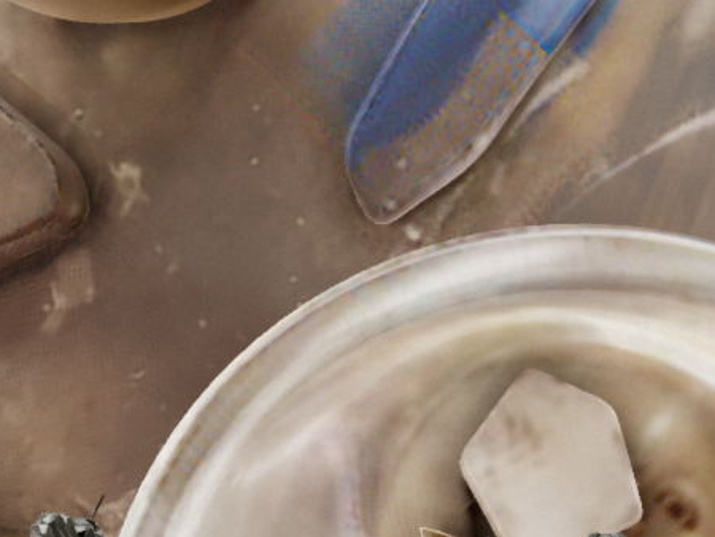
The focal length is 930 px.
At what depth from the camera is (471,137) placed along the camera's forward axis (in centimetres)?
22.0

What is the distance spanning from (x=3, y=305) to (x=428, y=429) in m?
0.12

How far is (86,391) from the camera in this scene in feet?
0.80

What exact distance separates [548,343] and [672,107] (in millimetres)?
78

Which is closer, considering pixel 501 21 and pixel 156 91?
pixel 501 21

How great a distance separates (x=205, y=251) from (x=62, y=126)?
0.169 ft

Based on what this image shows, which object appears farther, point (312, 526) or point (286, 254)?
point (286, 254)

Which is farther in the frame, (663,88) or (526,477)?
(663,88)

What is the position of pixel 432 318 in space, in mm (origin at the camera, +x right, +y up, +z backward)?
(11, -7, -135)

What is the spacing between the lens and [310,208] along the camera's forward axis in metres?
0.24

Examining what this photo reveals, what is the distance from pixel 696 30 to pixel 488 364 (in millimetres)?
101

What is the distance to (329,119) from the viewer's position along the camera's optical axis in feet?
0.78

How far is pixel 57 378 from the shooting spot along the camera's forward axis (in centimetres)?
24.5

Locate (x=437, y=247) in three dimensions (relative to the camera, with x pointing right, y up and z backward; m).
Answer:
(0.011, 0.003, -0.129)

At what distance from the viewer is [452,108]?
0.22m

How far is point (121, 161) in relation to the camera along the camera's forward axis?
0.24m

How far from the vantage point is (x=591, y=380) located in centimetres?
18.6

